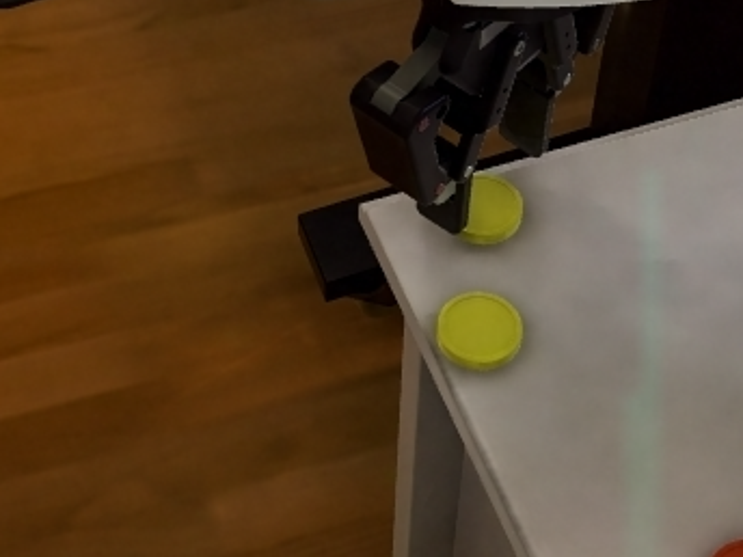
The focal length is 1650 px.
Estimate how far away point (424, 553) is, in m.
0.84
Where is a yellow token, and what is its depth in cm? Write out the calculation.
Position in the image: (476, 337)
Opposite edges: (436, 331), (522, 331)
Size in the image = 522 - 436 = 86 px
Real size ≈ 3.3 cm
Depth = focal length · real size / size in the image = 1650 · 3.3 / 86 = 63.3 cm
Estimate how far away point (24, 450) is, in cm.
130.2
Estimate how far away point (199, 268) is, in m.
1.42
